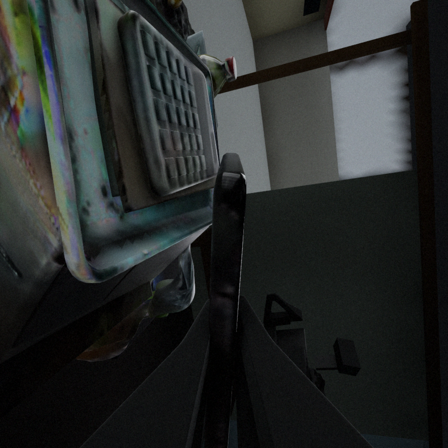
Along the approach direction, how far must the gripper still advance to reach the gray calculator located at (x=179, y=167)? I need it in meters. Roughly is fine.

I'd say 0.12 meters.

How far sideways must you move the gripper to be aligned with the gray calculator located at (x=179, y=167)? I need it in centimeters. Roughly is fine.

About 4 centimeters to the left, I think.

